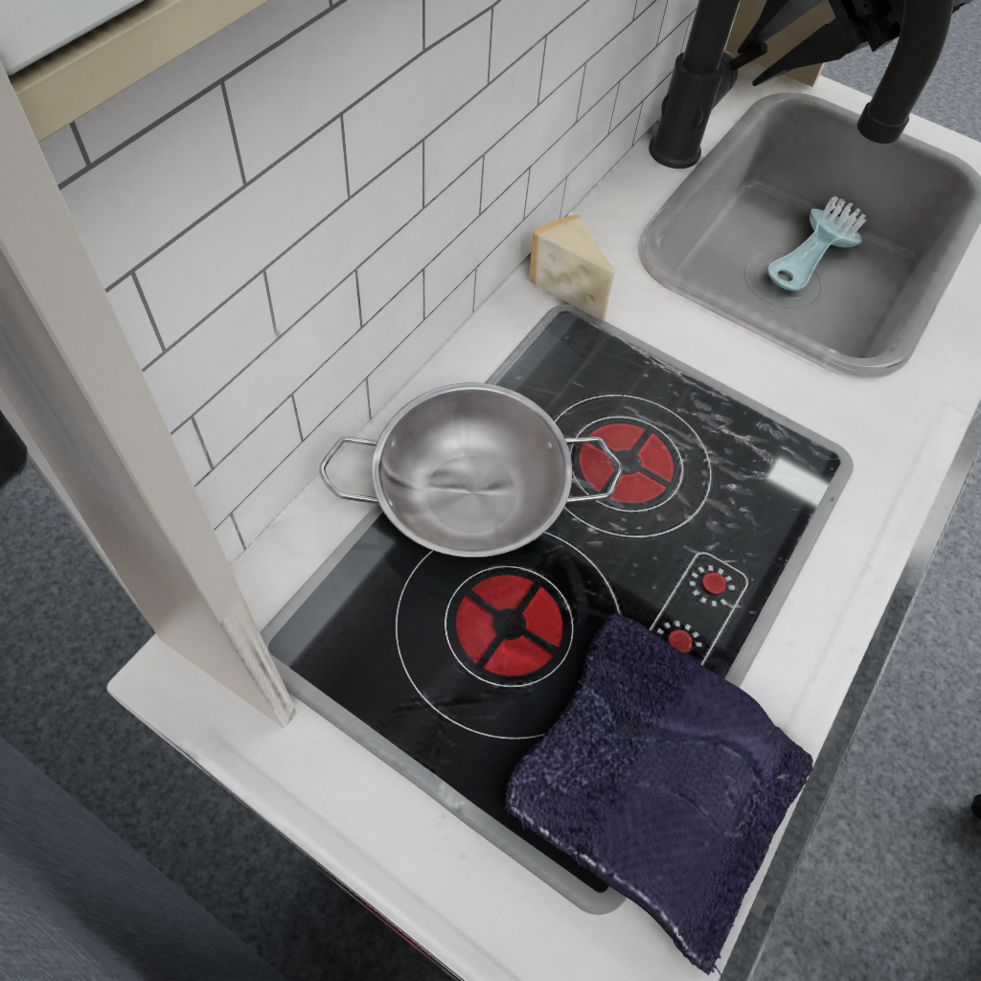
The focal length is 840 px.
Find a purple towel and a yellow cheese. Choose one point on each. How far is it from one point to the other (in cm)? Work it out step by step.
Purple towel: at (695, 792), depth ≈ 34.3 cm
Yellow cheese: at (561, 257), depth ≈ 48.6 cm
Difference across the image ≈ 26.3 cm
Depth difference = 48.6 - 34.3 = 14.3 cm
Straight-line distance = √(difference across the image² + depth difference²) = √(26.3² + 14.3²) = 29.9 cm
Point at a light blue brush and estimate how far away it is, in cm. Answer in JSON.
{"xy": [828, 225], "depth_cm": 63.3}
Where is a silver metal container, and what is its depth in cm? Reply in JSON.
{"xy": [439, 488], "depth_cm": 43.2}
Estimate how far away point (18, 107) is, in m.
0.12
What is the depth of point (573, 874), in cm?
34.2
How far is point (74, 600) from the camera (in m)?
1.06
